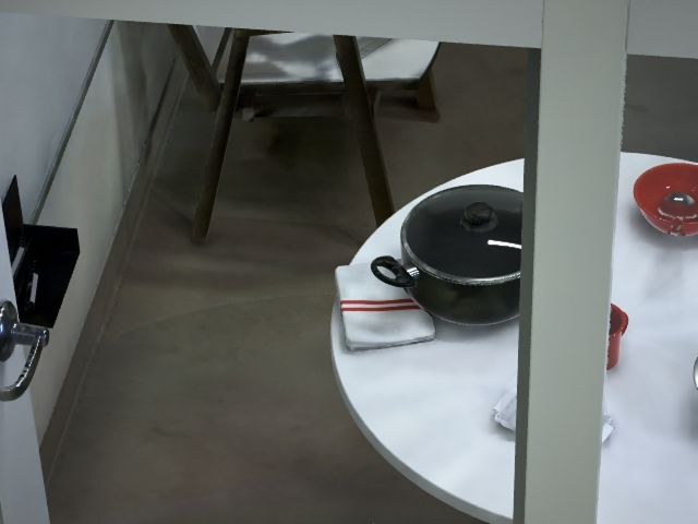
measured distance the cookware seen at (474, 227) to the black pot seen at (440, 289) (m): 0.12
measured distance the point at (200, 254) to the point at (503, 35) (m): 3.30
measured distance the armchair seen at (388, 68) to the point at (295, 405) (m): 0.72
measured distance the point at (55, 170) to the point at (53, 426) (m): 0.53
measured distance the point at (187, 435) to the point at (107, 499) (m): 0.22
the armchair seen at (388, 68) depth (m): 4.93
